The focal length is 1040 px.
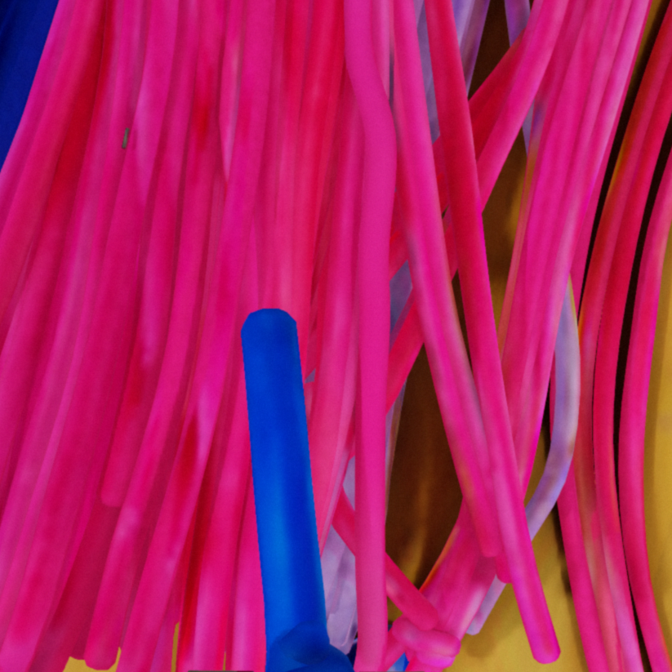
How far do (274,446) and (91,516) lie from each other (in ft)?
0.243

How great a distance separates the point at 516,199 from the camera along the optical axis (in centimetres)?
28.7

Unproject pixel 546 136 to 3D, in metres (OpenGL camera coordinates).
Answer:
(0.050, 0.047, -0.249)

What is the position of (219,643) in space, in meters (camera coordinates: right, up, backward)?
(-0.020, -0.053, -0.179)

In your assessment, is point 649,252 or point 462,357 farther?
point 649,252

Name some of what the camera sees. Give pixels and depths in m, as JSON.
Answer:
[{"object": "hot pink strand", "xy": [571, 537], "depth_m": 0.274}, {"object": "hot pink pipe cleaner", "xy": [381, 147], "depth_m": 0.202}]

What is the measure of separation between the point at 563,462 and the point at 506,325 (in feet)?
0.136

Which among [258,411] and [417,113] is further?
[417,113]

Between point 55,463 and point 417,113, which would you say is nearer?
point 55,463

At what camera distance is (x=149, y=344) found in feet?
0.619

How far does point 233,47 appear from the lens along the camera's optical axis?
20.0 centimetres

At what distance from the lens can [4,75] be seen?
0.783 ft

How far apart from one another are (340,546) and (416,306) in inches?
2.37

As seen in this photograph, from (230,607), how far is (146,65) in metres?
0.101

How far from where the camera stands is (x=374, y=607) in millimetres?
205

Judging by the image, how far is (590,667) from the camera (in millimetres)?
272

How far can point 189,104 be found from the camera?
200 millimetres

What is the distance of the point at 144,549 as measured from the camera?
0.631 feet
